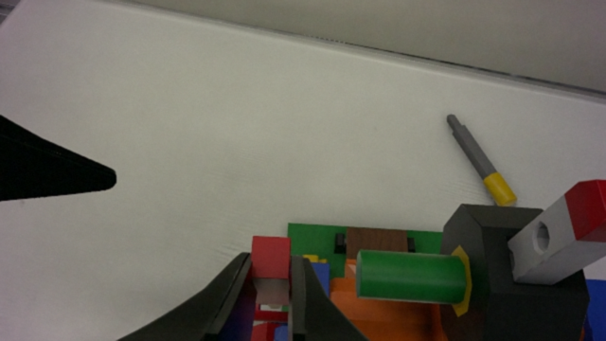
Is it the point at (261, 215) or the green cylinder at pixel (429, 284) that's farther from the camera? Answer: point at (261, 215)
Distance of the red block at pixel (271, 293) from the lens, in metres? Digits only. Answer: 0.150
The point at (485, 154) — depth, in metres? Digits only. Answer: 0.470
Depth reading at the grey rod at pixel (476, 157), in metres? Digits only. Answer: 0.468
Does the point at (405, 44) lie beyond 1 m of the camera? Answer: no
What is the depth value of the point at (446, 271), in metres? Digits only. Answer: 0.146
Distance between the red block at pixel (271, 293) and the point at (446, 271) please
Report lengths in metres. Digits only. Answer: 0.057
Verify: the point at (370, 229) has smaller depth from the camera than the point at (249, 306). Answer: no
